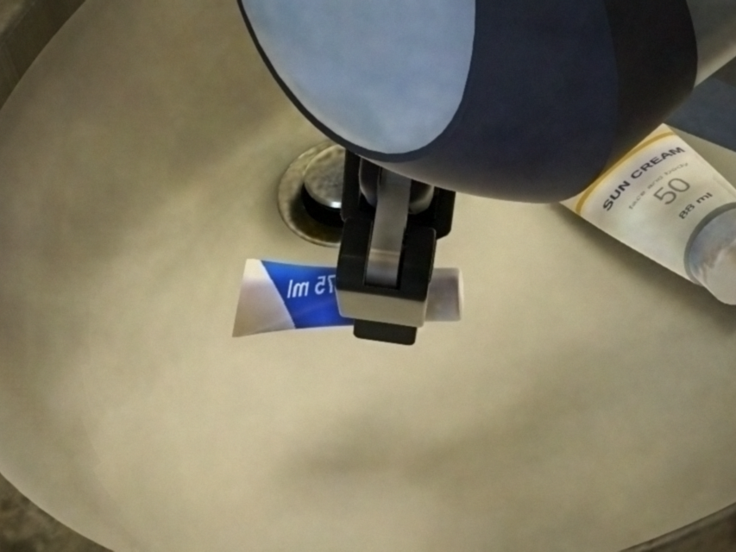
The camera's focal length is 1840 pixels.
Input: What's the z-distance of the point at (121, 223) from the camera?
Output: 74.3 cm
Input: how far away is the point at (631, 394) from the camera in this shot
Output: 70.0 cm
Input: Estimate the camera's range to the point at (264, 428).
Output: 71.6 cm
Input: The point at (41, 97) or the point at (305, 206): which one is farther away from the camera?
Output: the point at (305, 206)
